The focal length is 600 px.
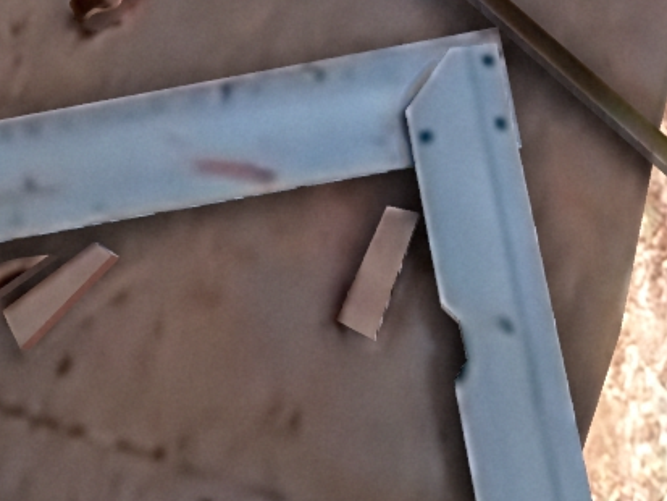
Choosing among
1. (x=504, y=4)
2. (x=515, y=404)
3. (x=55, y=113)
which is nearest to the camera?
(x=515, y=404)

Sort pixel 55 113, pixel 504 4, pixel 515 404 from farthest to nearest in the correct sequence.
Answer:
pixel 55 113
pixel 504 4
pixel 515 404

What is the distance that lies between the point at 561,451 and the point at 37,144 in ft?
0.606

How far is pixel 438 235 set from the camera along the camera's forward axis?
0.174 metres

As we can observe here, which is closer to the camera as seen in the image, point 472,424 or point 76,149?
point 472,424

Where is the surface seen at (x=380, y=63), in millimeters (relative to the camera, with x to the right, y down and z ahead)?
(17, -59, 195)

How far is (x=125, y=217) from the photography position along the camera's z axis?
0.660ft

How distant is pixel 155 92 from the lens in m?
0.208

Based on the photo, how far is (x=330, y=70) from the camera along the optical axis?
19.8cm

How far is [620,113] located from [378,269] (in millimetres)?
90

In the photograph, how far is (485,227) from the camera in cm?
17.2

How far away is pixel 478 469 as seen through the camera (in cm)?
15.9

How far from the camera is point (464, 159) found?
177 mm

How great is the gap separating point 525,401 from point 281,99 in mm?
119

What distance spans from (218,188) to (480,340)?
3.67 inches

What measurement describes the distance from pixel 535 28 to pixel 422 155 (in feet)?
0.188

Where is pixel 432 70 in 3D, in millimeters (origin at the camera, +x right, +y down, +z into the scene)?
(33, -57, 191)

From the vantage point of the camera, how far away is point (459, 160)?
0.177 metres

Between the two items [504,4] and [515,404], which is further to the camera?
[504,4]

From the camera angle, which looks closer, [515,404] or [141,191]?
[515,404]

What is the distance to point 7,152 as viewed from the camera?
0.213 metres

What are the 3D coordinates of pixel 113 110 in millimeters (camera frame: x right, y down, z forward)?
(-66, -44, 209)
